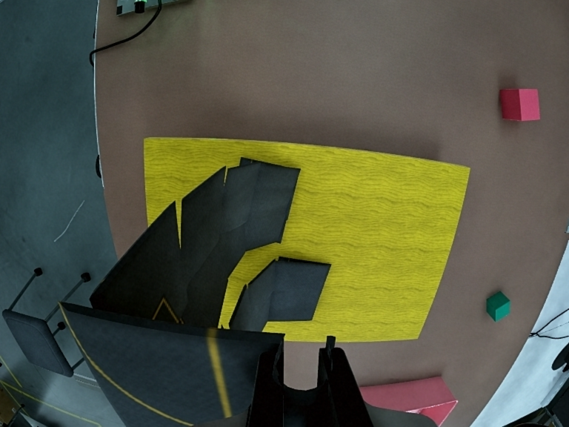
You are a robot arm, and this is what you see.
is the camera less than 0.2 m away from the green cube at (501, 302)
Answer:
no
Checking: how far is the pink cube at (513, 108) from my camera right now?
Answer:
The camera is 0.408 m from the pink cube at (513, 108).
between the denim trousers at (145, 358) and the spot at pixel (21, 146) which is further from camera
Answer:
the spot at pixel (21, 146)
how much behind the spot at pixel (96, 316) is the stool at (37, 353)
Answer:
That's about 1.014 m.
